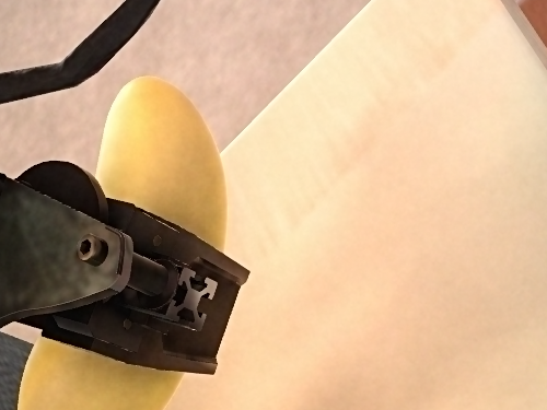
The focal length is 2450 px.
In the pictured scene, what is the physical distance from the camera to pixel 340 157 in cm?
56.1

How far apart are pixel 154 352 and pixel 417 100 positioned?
10.7 centimetres

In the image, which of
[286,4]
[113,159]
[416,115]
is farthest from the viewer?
[286,4]

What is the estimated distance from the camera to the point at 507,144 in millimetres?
531

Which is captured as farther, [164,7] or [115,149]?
[164,7]

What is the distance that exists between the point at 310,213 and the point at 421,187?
31mm

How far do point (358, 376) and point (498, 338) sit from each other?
0.04 metres

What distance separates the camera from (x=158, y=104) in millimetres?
518

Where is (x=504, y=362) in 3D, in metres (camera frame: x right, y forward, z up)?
(0.048, 0.513, -0.033)

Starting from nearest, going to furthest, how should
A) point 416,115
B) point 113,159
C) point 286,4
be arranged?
1. point 113,159
2. point 416,115
3. point 286,4

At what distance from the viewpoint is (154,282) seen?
1.488 feet

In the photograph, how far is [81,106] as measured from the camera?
1.78 metres

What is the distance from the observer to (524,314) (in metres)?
0.51

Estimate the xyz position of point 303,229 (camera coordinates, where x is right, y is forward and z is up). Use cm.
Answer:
(0.7, 56.1, -0.6)

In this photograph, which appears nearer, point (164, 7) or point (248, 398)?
point (248, 398)

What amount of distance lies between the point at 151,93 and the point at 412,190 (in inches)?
2.55

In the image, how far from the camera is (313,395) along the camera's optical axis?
1.784ft

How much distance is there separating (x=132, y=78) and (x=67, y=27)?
9.2 centimetres

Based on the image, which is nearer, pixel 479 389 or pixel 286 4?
pixel 479 389

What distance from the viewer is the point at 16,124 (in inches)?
71.72

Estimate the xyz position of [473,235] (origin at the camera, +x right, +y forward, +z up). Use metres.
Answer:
(0.043, 0.529, -0.007)

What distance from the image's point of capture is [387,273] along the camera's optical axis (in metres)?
0.54

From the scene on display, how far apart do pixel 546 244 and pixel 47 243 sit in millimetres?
117
